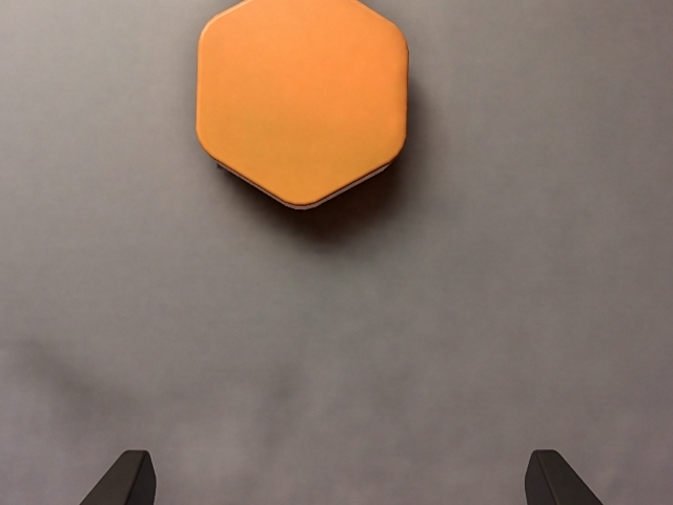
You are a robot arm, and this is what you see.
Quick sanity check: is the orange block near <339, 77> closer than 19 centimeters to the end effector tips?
Yes
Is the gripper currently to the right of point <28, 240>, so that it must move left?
Yes
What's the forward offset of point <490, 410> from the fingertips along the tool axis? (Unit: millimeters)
36 millimeters from the fingertips.
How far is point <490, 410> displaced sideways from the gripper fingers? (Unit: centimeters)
3.8 centimeters to the right to line up with point <490, 410>.
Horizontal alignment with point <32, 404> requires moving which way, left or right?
The answer is left.
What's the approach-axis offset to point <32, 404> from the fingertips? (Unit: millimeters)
33 millimeters more.
